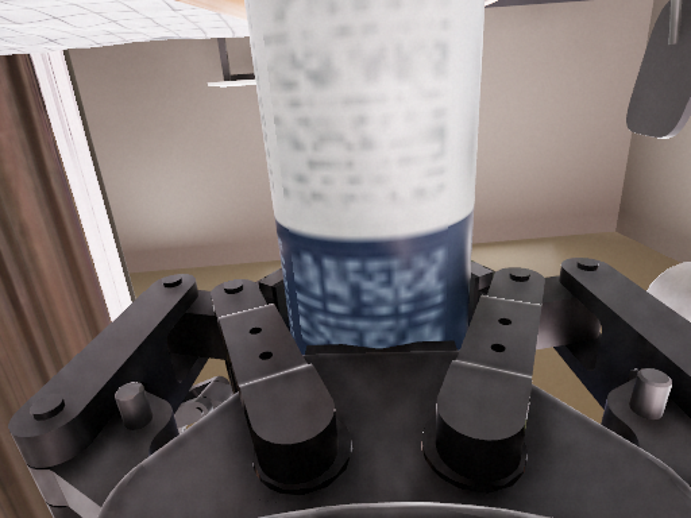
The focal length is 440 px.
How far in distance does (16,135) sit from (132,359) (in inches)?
30.31

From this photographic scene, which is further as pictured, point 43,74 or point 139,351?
point 43,74

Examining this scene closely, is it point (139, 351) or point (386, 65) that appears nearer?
point (386, 65)

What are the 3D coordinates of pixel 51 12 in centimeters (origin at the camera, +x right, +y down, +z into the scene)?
(-27.9, -23.4, 41.6)

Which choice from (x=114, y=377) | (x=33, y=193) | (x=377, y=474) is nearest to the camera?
(x=377, y=474)

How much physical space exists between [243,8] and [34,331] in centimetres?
63.0

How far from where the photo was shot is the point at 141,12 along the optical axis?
44.9 cm

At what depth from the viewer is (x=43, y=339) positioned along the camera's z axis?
2.337 ft

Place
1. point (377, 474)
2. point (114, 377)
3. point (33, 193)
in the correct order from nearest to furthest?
point (377, 474) < point (114, 377) < point (33, 193)

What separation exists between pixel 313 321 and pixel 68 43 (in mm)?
679

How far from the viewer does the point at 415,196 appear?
3.16 inches

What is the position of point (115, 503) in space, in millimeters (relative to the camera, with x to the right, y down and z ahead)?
(-32, 34, 61)

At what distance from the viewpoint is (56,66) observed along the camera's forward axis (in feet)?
2.400

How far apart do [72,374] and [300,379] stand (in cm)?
5.0

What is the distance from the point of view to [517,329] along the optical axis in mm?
81

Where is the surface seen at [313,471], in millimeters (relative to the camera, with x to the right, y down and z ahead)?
(-4, 29, 60)

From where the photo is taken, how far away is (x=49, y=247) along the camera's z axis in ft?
2.395

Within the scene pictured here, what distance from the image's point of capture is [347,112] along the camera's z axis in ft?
0.242

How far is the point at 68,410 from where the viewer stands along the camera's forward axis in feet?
0.250

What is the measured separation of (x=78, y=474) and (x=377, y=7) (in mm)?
90

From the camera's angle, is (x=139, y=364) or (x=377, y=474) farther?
(x=139, y=364)

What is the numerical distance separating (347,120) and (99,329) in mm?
919

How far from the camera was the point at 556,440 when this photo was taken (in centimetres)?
6.5
